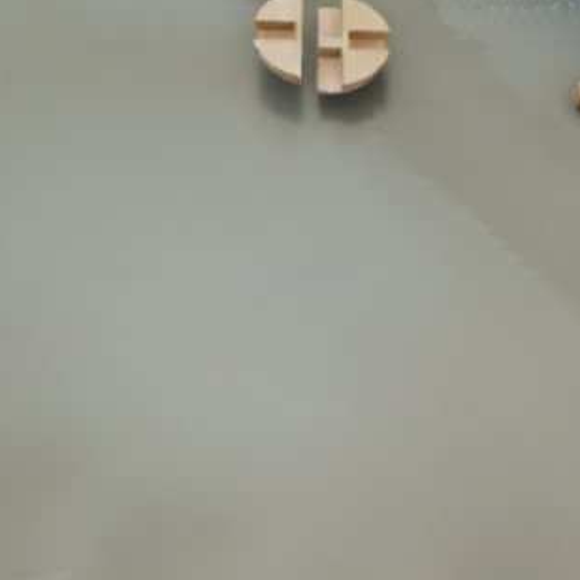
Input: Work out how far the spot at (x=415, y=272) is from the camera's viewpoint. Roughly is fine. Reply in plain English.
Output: The spot at (x=415, y=272) has a depth from the camera of 60 centimetres.
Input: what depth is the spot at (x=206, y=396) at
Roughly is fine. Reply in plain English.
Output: As far as I can tell, the spot at (x=206, y=396) is 56 centimetres from the camera.
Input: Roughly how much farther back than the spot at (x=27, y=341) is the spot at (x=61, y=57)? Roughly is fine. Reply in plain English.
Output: From the viewpoint, the spot at (x=61, y=57) is farther than the spot at (x=27, y=341) by approximately 9 centimetres.
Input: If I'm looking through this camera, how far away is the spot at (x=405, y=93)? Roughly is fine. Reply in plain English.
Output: The distance between the lens and the spot at (x=405, y=93) is 65 centimetres.
